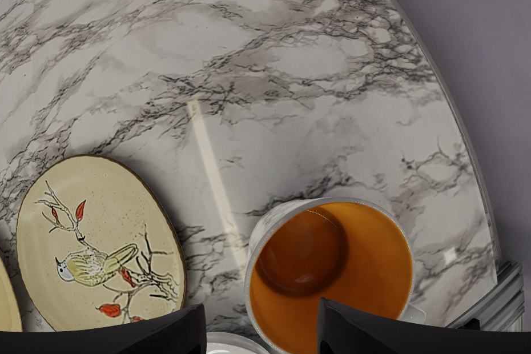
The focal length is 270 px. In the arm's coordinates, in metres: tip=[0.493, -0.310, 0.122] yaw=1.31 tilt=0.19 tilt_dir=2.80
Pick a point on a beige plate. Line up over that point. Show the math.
Beige plate: pixel (120, 244)
Spot straight below the gripper: (254, 249)
Gap right in the image ≈ -0.122 m
Gap up in the image ≈ -0.005 m
Image right, in the arm's axes = (cos(yaw), sin(yaw)) = (cos(1.31), sin(1.31)) = (0.258, 0.966)
Image up, in the arm's axes = (-sin(yaw), cos(yaw)) = (-0.966, 0.258)
Move = gap right × image right + gap up × image up = -0.122 × (0.258, 0.966) + (-0.005) × (-0.966, 0.258) = (-0.027, -0.119) m
Goal = tip + move = (0.493, -0.310) + (-0.027, -0.119) = (0.466, -0.429) m
Length of the move = √((-0.027)² + (-0.119)²) = 0.122 m
Lined up already (within 0.02 m)? 0.122 ≥ 0.02, so no
